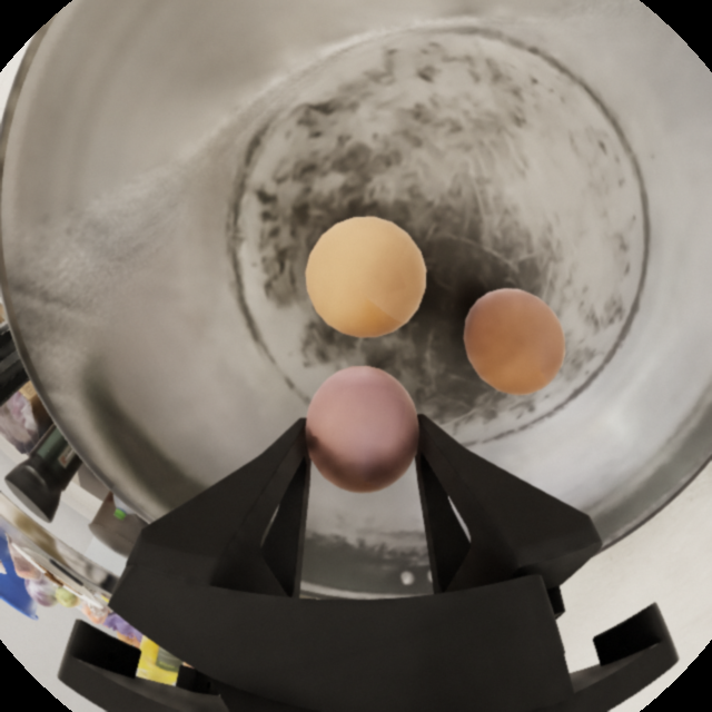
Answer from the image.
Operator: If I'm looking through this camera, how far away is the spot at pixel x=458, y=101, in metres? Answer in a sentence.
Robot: Measured from the camera, the spot at pixel x=458, y=101 is 0.098 m away.
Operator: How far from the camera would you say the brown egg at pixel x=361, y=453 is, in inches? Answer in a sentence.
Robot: Looking through the camera, the brown egg at pixel x=361, y=453 is about 3.5 in away.
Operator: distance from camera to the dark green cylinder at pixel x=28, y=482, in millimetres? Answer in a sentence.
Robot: Seen from the camera, the dark green cylinder at pixel x=28, y=482 lies at a depth of 406 mm.
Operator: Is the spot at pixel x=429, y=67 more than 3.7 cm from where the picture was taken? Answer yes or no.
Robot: Yes
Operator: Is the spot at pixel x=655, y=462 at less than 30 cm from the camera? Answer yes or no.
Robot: Yes
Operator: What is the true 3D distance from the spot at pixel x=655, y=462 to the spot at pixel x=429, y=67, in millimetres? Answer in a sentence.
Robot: Measured in 3D, the distance from the spot at pixel x=655, y=462 to the spot at pixel x=429, y=67 is 246 mm.
